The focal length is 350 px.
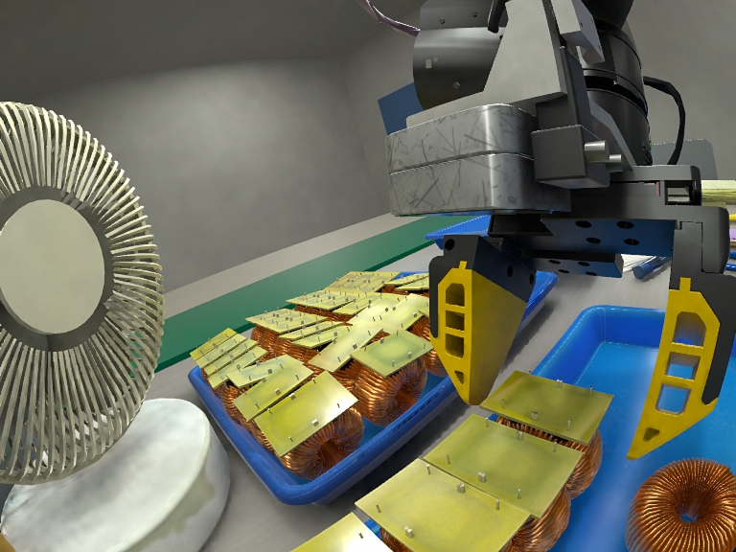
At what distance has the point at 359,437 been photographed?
0.19 meters

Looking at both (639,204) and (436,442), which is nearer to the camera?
(639,204)

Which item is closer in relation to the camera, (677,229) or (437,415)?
(677,229)

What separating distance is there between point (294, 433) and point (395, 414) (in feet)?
0.25

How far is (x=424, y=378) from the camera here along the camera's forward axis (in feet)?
0.74

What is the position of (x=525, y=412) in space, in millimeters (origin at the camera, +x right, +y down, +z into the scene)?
(63, 54, 120)

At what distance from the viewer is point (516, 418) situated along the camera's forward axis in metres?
0.12

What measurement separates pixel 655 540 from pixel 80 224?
0.975 feet

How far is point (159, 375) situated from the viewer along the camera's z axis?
1.380 feet

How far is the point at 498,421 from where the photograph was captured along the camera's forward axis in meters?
0.14

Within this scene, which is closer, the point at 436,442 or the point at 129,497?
the point at 129,497

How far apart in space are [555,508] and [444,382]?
0.12 meters

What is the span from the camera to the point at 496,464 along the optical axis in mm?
101

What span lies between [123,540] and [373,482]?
0.468 ft

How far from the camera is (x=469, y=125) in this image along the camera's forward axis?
0.223ft

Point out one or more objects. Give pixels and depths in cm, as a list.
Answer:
- finished coil (479,465): 10.3 cm
- white desk fan (171,477): 15.0 cm

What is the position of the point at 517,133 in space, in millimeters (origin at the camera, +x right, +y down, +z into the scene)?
(32, -30, 64)

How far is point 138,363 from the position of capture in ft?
0.58
